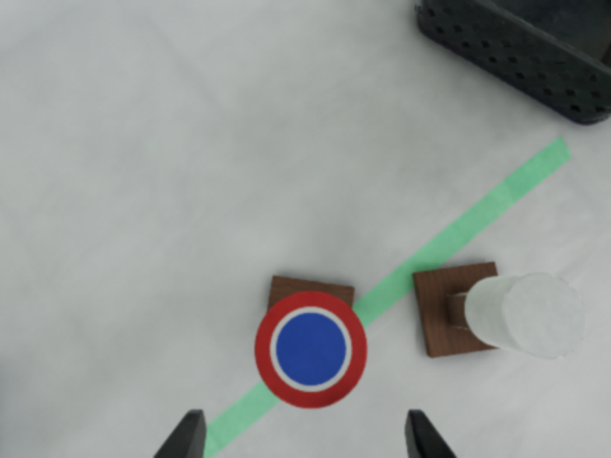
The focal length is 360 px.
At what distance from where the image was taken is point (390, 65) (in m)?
0.299

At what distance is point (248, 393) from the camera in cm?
25.2

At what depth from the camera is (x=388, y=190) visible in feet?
0.916

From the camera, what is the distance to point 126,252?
271mm

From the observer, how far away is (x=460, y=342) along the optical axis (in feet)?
0.820

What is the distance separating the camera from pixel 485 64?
0.290 metres

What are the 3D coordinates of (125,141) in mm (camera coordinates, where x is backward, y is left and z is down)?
(-287, 144, -70)

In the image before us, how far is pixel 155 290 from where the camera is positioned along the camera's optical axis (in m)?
0.265

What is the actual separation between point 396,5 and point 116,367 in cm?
36.5

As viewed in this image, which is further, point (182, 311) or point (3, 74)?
point (3, 74)

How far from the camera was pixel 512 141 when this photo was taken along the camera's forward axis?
11.28 inches

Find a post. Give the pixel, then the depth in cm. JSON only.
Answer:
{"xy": [522, 323], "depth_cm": 16.7}

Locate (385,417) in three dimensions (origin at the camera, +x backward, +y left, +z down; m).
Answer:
(-0.249, -0.055, 0.131)

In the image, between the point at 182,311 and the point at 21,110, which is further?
the point at 21,110

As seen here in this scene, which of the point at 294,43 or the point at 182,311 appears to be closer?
the point at 182,311

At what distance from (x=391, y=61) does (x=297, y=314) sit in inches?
9.94

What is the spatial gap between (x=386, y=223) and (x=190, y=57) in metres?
0.212

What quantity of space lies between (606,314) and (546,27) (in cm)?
23.6
